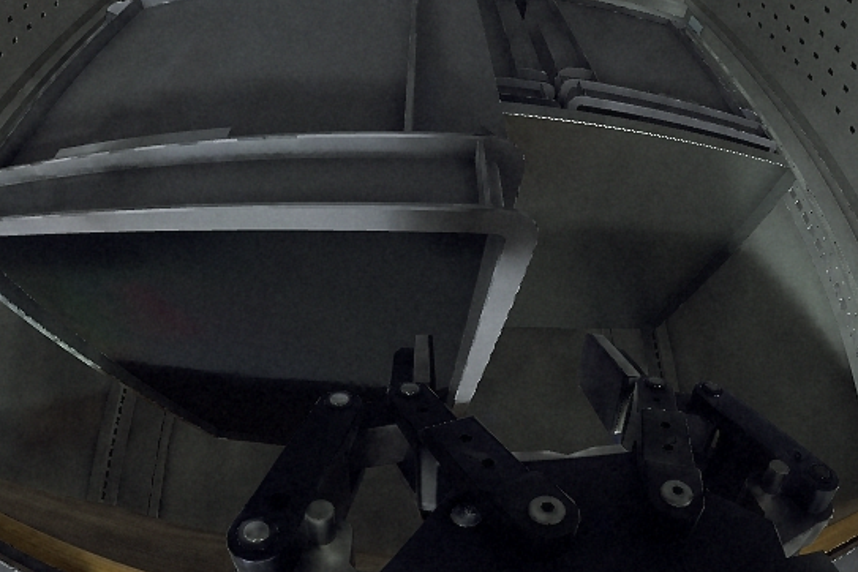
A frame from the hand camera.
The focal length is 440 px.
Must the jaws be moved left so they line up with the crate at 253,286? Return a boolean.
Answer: true
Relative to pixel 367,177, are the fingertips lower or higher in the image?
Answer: lower
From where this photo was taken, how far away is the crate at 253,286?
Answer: 24.6 cm
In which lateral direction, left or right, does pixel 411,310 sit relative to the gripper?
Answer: left
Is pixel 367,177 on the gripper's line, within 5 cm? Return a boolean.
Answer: false
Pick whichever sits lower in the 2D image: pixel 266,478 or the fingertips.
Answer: pixel 266,478
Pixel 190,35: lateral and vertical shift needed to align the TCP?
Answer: left 21.7 cm; up 17.9 cm
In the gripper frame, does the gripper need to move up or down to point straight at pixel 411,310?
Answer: down
